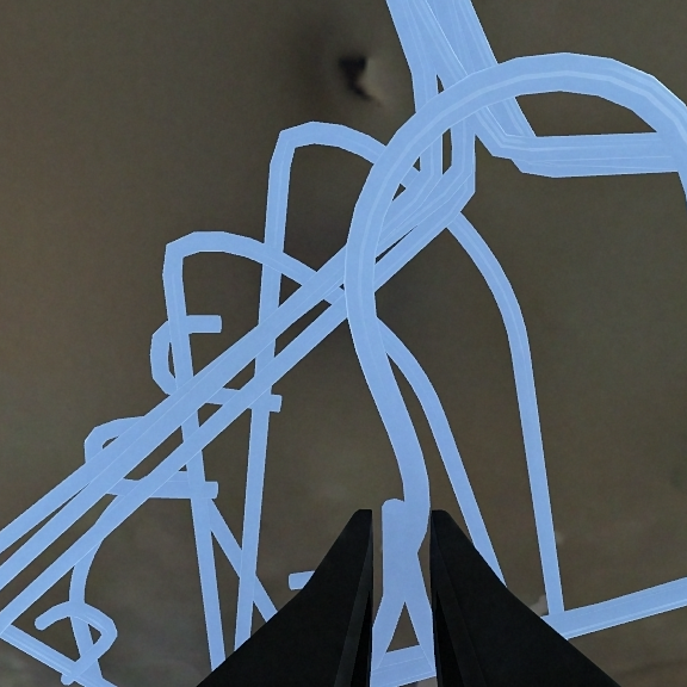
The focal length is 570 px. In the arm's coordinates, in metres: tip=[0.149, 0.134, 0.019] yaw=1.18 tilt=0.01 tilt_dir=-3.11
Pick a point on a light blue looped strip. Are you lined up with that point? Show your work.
Light blue looped strip: at (51, 573)
Going straight down, the gripper lands at: (399, 415)
Offset right in the image ≈ -0.097 m
Offset up in the image ≈ -0.039 m
Image right, in the arm's axes = (cos(yaw), sin(yaw)) = (cos(1.18), sin(1.18)) = (0.381, 0.925)
Image up, in the arm's axes = (-sin(yaw), cos(yaw)) = (-0.925, 0.381)
Move = offset right × image right + offset up × image up = -0.097 × (0.381, 0.925) + (-0.039) × (-0.925, 0.381) = (-0.001, -0.105) m
New position = tip + move = (0.149, 0.134) + (-0.001, -0.105) = (0.148, 0.029) m
Length of the move = √((-0.001)² + (-0.105)²) = 0.105 m
Lined up (within 0.02 m)? 0.105 ≥ 0.02, so no
